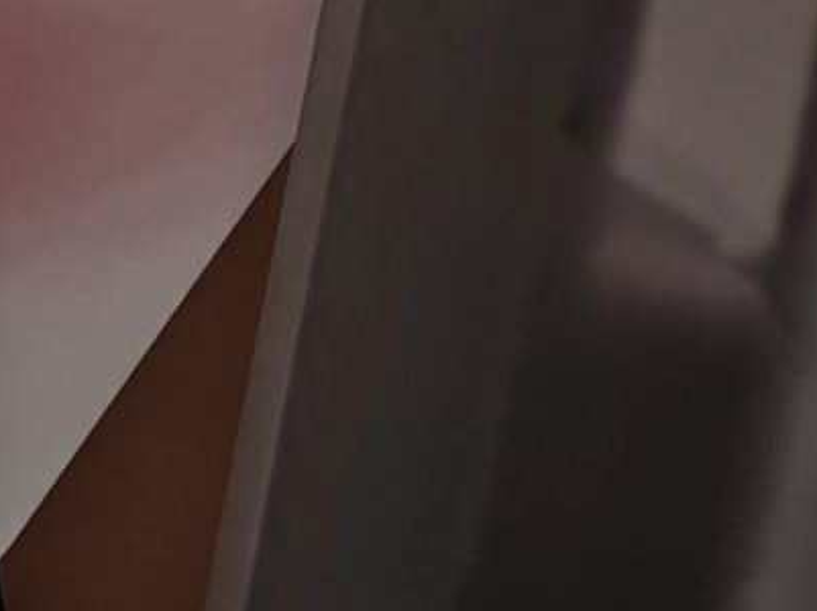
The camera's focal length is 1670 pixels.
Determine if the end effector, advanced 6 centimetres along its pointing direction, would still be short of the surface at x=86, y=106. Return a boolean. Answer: false
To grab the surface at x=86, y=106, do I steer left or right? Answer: Looks like left.
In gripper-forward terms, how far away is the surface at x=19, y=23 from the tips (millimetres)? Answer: Estimated 34 millimetres.
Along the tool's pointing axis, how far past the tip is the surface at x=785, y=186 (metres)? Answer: 0.013 metres forward.
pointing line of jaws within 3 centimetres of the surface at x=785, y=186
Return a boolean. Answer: true
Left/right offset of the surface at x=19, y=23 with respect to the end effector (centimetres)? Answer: Something like 3.7 centimetres to the left.
